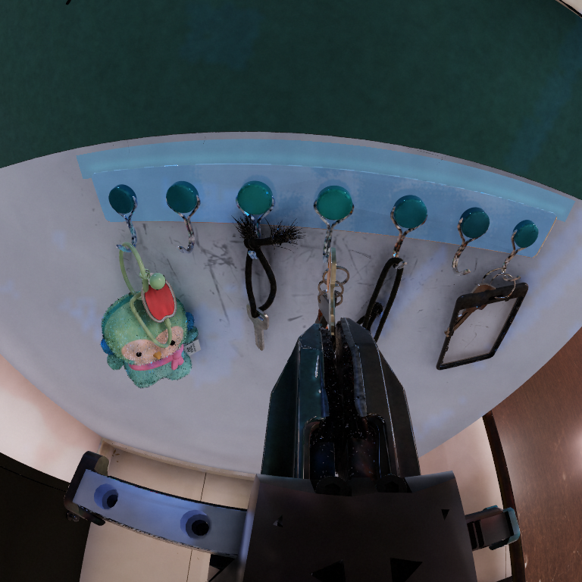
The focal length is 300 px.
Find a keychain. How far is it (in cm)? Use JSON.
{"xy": [324, 299], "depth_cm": 14.9}
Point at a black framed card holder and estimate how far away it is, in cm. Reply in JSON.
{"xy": [464, 335], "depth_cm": 22.3}
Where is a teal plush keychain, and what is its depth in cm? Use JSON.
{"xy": [129, 337], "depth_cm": 19.3}
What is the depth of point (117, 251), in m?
0.20
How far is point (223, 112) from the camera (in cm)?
12.9
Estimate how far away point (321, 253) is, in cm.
19.0
